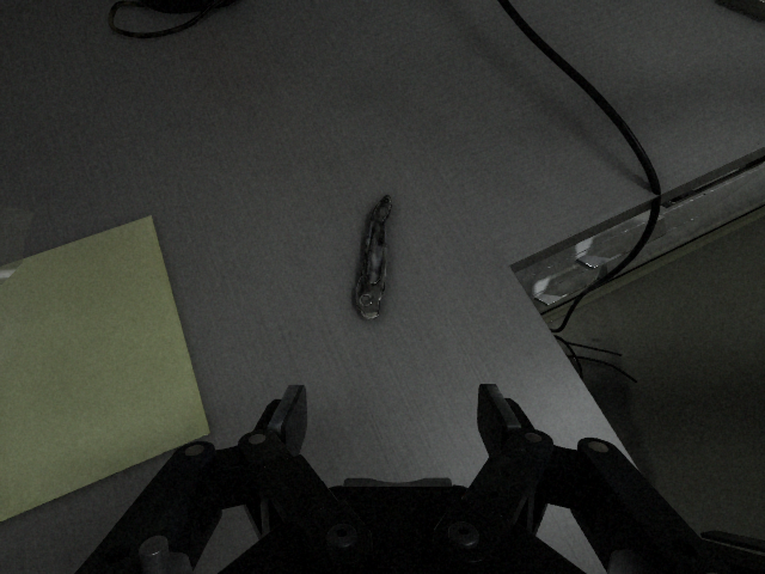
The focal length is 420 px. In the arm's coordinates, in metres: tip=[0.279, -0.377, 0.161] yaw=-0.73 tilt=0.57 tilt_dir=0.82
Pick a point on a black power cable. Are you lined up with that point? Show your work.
Black power cable: at (526, 28)
Spot straight below the gripper: (385, 415)
Gap right in the picture: about 0.146 m
Gap up in the picture: about 0.377 m
Picture right, in the arm's axes = (cos(yaw), sin(yaw)) = (cos(-0.73), sin(-0.73)) = (0.745, -0.667)
Picture up, in the arm's axes = (-sin(yaw), cos(yaw)) = (0.667, 0.745)
Move = gap right * picture right + gap up * picture up = 0.146 * (0.745, -0.667) + 0.377 * (0.667, 0.745) = (0.360, 0.183) m
Target = tip + move = (0.279, -0.377) + (0.360, 0.183) = (0.639, -0.194) m
Length of the move = sqrt(0.360^2 + 0.183^2) = 0.404 m
Lined up (within 0.02 m)? 0.404 >= 0.02, so no
